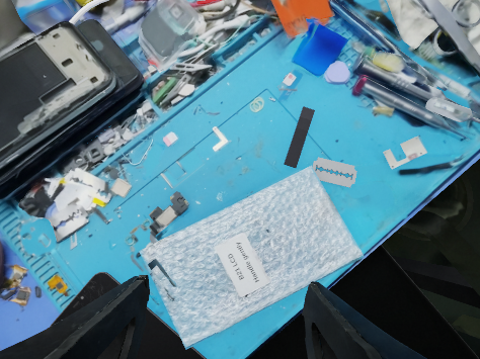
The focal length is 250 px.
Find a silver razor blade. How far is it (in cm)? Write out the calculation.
Pixel: (330, 165)
Edges: (311, 167), (356, 177)
Span in the image = √((356 − 311)² + (177 − 167)²) = 46 px
True span ≈ 4.2 cm
Depth = focal length × true span / span in the image = 250 × 4.2 / 46 = 22.8 cm
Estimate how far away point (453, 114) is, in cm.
22.6
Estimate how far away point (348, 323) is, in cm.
6.1
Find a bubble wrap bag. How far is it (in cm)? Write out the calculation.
Pixel: (234, 259)
Edges: (162, 300), (338, 212)
Span in the image = √((338 − 162)² + (300 − 212)²) = 197 px
True span ≈ 17.4 cm
Depth = focal length × true span / span in the image = 250 × 17.4 / 197 = 22.1 cm
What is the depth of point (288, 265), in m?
0.218
